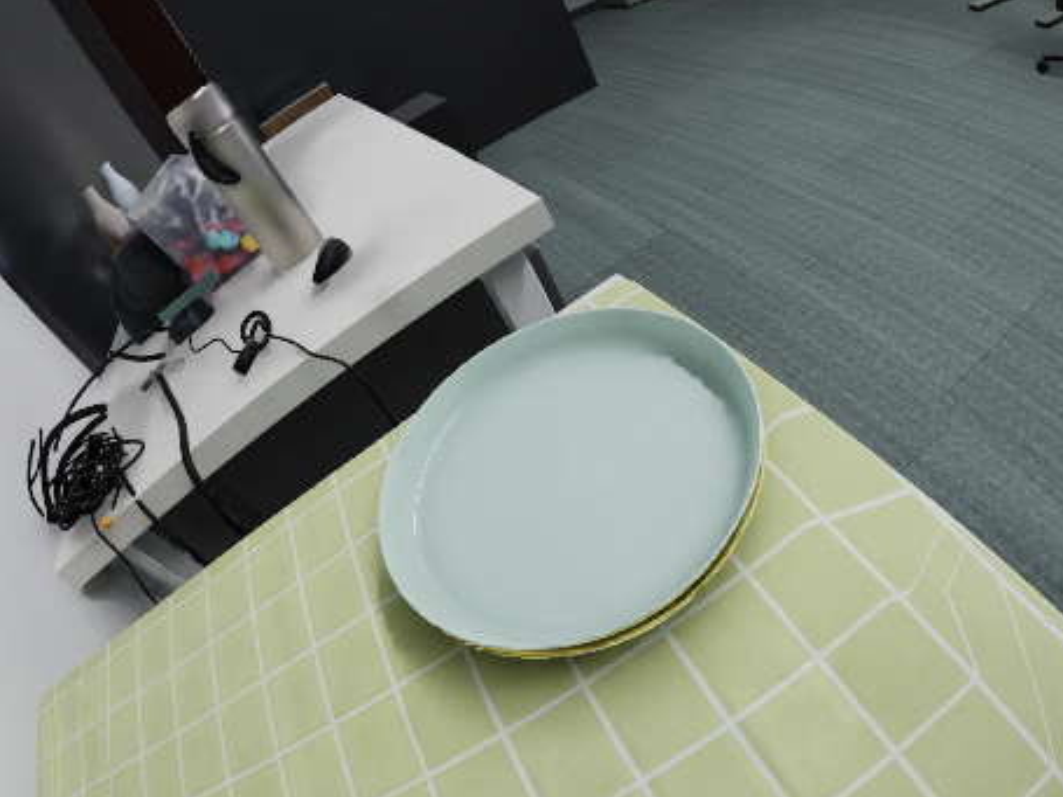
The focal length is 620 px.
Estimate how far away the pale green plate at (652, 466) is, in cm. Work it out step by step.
True size ≈ 18.4 cm
Edges: (387, 571), (754, 388)
Size in the image = sqrt((754 - 387)^2 + (571 - 388)^2) = 410 px
Depth = focal length * true size / size in the image = 620 * 18.4 / 410 = 27.8 cm
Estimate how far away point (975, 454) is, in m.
0.949
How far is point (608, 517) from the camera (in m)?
0.261
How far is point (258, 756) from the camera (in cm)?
25.7
